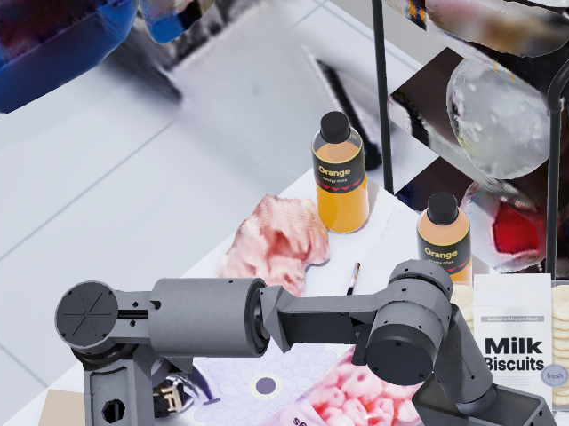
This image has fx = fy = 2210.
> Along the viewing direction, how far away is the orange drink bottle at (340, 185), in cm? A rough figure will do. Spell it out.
two hundred thirty-nine centimetres
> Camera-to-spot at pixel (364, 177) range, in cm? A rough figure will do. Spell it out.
two hundred forty-one centimetres
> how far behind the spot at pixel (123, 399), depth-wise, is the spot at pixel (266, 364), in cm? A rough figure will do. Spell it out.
thirty-five centimetres
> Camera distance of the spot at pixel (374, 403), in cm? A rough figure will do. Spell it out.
two hundred twenty-three centimetres
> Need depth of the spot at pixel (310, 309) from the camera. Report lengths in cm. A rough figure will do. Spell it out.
one hundred ninety-two centimetres
